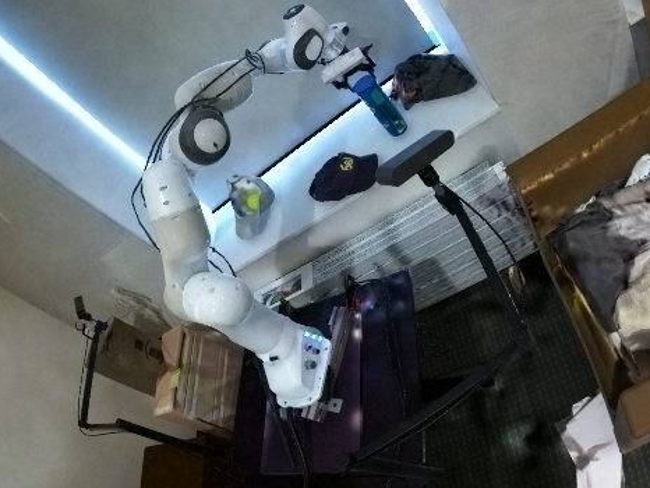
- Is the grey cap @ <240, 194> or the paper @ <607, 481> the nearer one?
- The paper
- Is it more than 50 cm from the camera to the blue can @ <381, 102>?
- Yep
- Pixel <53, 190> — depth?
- 116 cm
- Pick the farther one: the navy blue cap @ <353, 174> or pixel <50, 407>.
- Pixel <50, 407>
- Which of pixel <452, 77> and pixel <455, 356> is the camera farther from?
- Pixel <455, 356>
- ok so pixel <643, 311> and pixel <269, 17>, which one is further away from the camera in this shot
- Pixel <269, 17>
